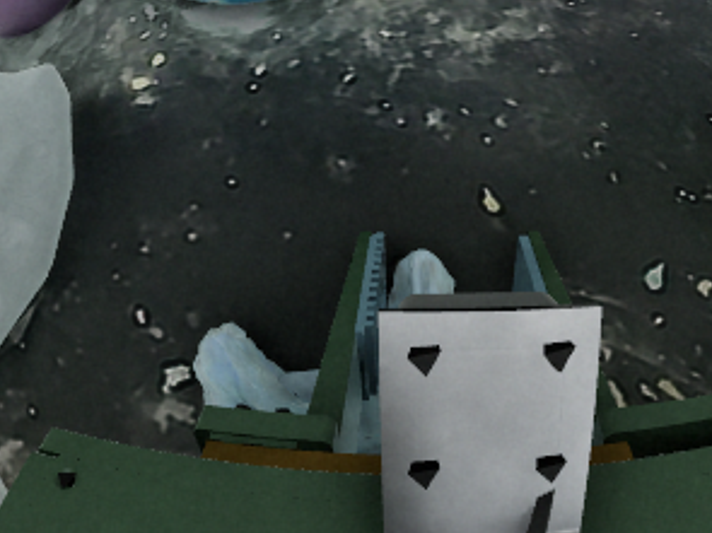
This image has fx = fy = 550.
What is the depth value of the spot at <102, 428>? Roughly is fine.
about 17 centimetres
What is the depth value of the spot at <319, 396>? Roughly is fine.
about 11 centimetres
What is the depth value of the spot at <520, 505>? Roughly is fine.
about 7 centimetres
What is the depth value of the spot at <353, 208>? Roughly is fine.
about 19 centimetres
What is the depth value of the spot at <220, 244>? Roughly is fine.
about 19 centimetres
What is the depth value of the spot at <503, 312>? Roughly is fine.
about 6 centimetres
